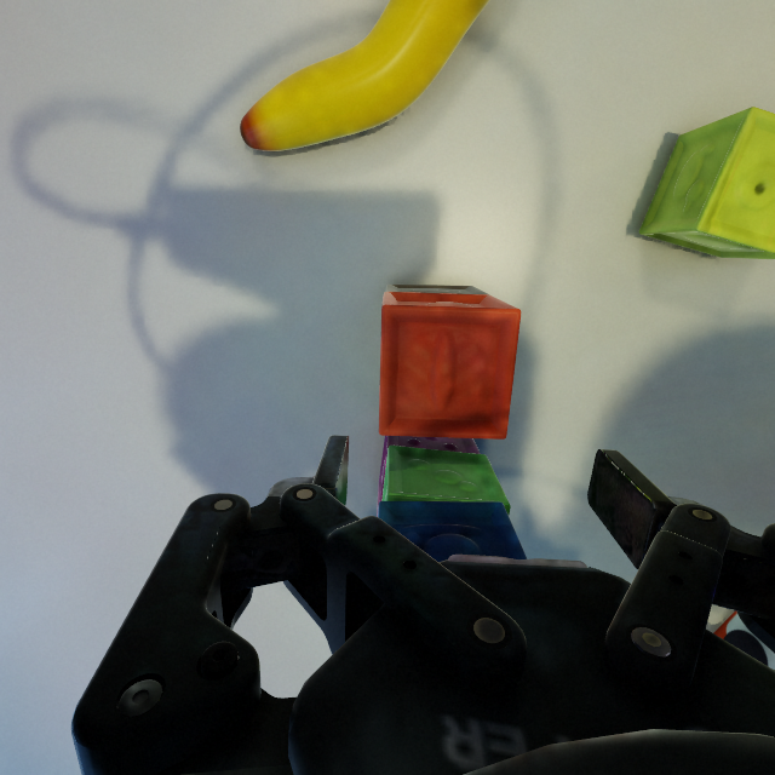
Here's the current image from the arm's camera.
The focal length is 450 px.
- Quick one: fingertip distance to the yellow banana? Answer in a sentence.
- The yellow banana is 6.8 inches away.
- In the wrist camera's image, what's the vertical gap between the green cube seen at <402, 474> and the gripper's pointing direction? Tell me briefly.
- 1.3 inches down in the tool frame.
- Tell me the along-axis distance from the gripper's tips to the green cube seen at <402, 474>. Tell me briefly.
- 1.5 inches in the pointing direction.
